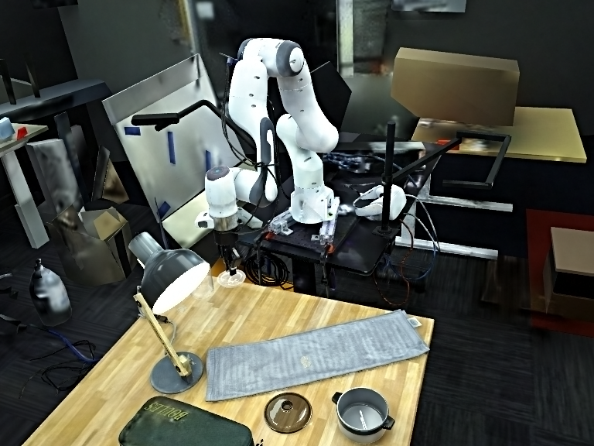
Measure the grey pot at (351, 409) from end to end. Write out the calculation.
Real span ~ 13.3 cm
Edge pixels: (357, 387), (372, 441)
Span in the image = sqrt((372 - 357)**2 + (441 - 387)**2) = 56 px
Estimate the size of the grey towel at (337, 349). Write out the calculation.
Real span ~ 62.4 cm
Edge pixels: (207, 376), (418, 333)
Span in the image = sqrt((418 - 207)**2 + (376 - 333)**2) = 215 px
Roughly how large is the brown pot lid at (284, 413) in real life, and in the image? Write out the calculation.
Real span ~ 12.6 cm
Edge pixels: (262, 413), (312, 413)
Span in the image = 312 - 262 = 50 px
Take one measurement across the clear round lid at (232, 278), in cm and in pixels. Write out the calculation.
Real span ~ 9.3 cm
Edge pixels: (217, 280), (245, 277)
Span in the image = sqrt((245 - 217)**2 + (280 - 277)**2) = 28 px
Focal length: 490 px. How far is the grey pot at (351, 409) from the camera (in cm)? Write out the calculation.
Depth = focal length * real span / span in the image = 490 * 13.3 / 56 = 116.4 cm
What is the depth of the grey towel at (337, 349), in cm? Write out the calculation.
Depth = focal length * real span / span in the image = 490 * 62.4 / 215 = 142.2 cm
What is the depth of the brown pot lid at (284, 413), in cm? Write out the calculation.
Depth = focal length * real span / span in the image = 490 * 12.6 / 50 = 123.5 cm
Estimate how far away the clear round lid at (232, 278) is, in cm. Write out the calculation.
Depth = focal length * real span / span in the image = 490 * 9.3 / 28 = 162.8 cm
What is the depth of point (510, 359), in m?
2.314
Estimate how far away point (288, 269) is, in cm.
302.5
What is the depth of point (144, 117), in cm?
179.6
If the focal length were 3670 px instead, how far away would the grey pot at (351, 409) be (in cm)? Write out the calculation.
Depth = focal length * real span / span in the image = 3670 * 13.3 / 56 = 871.6 cm
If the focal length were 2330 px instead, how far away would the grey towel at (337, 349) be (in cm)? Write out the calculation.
Depth = focal length * real span / span in the image = 2330 * 62.4 / 215 = 676.2 cm
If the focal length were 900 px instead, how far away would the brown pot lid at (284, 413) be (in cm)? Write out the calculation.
Depth = focal length * real span / span in the image = 900 * 12.6 / 50 = 226.8 cm
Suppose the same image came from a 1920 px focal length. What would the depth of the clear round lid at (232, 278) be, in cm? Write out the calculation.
Depth = focal length * real span / span in the image = 1920 * 9.3 / 28 = 637.7 cm
